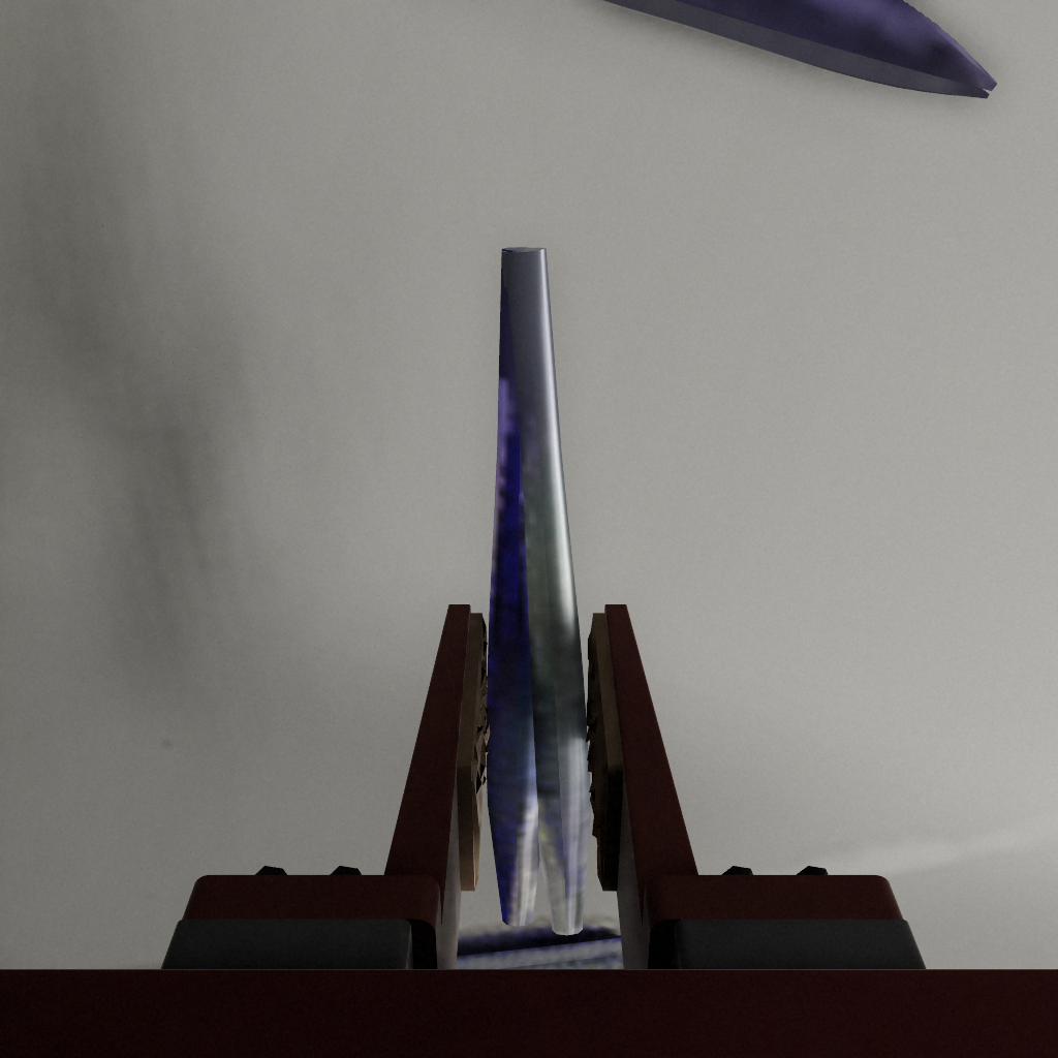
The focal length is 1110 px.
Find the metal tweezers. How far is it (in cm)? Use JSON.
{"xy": [529, 623], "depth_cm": 17.2}
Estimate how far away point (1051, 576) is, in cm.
23.5
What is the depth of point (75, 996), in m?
0.100
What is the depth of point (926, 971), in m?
0.102
